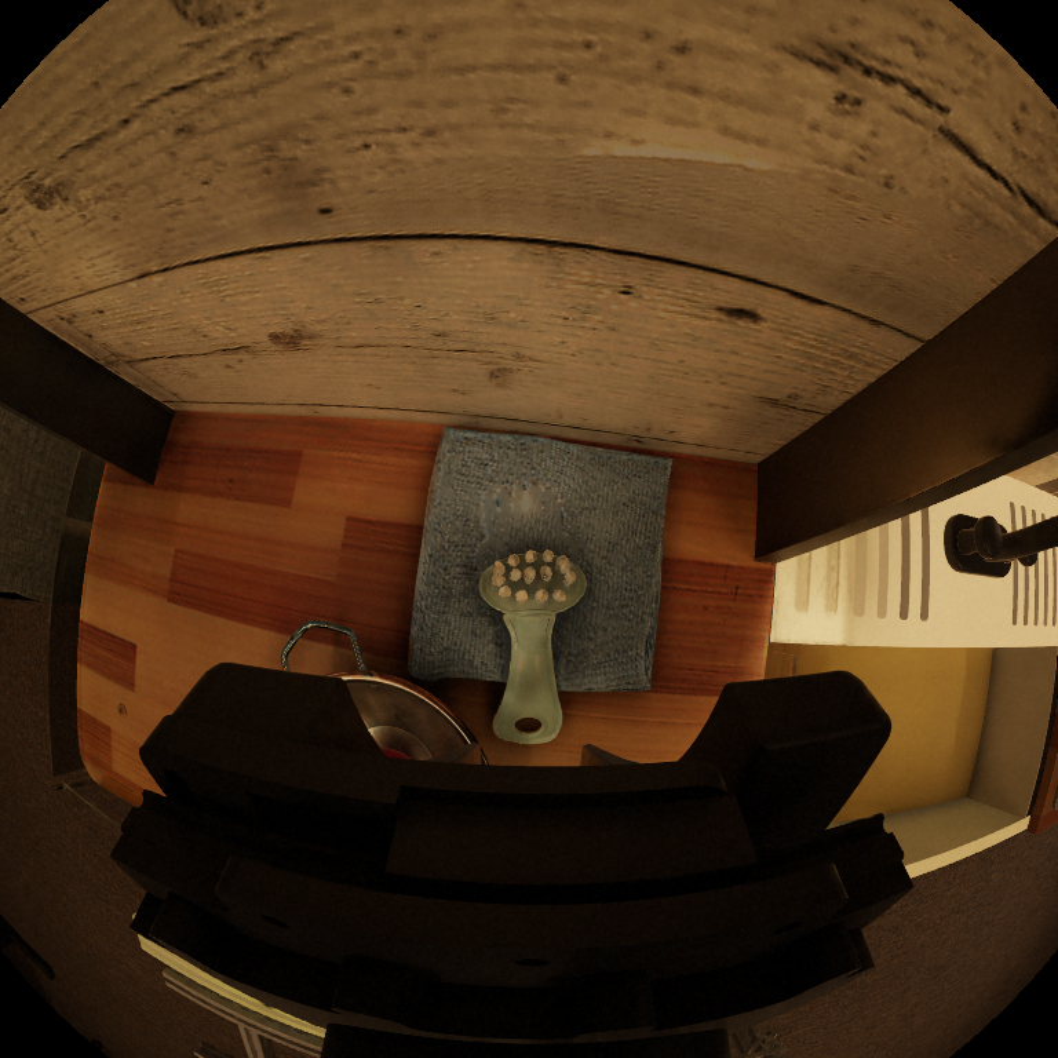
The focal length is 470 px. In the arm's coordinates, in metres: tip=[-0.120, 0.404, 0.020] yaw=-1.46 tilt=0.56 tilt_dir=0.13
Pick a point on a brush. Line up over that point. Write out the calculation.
Brush: at (513, 588)
Spot straight below the gripper: (531, 726)
Offset right in the image ≈ -0.009 m
Offset up in the image ≈ 0.058 m
Image right, in the arm's axes = (cos(yaw), sin(yaw)) = (cos(-1.46), sin(-1.46)) = (0.111, -0.994)
Image up, in the arm's axes = (-sin(yaw), cos(yaw)) = (0.994, 0.111)
Move = offset right · image right + offset up · image up = -0.009 · (0.111, -0.994) + 0.058 · (0.994, 0.111) = (0.057, 0.015) m
New position = tip + move = (-0.120, 0.404) + (0.057, 0.015) = (-0.063, 0.419) m
Distance to move = √(0.057² + 0.015²) = 0.059 m
Lined up before moving (within 0.02 m)? 0.059 ≥ 0.02, so no
